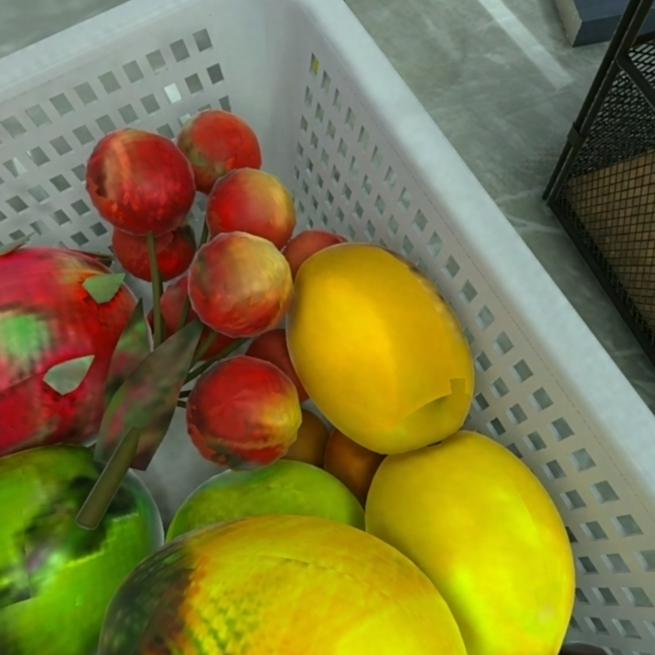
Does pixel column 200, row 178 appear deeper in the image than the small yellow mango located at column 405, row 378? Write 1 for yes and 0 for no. 1
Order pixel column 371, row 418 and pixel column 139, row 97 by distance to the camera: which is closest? Pixel column 371, row 418.
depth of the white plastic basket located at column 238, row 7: 219 millimeters.
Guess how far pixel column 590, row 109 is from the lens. 216 millimeters.
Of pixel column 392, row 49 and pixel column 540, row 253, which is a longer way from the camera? Pixel column 392, row 49.
